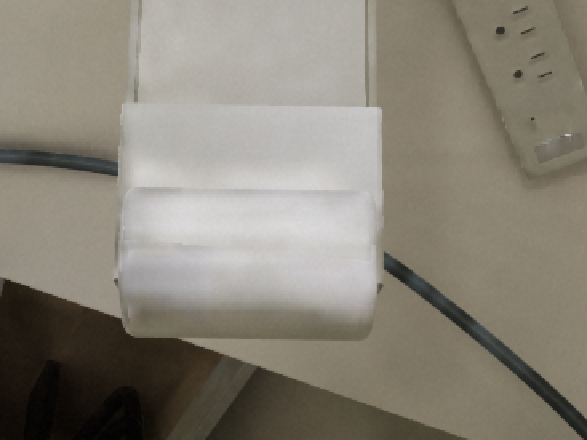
Input: please estimate depth for the white desk lamp at (291, 138)
Round it. Say it as you would aloud.
Output: Fourteen centimetres
Input: please estimate depth for the white power strip at (539, 108)
Round it. Say it as you would aloud.
Output: Fifty-five centimetres
Input: please estimate depth for pixel (138, 194)
Round it. Say it as you would aloud.
Output: Thirteen centimetres
Input: please estimate depth for pixel (256, 109)
Round it. Say it as you would aloud.
Output: Fourteen centimetres
Input: please estimate depth for pixel (445, 69)
Round it. Say it as you would aloud.
Output: Fifty-seven centimetres
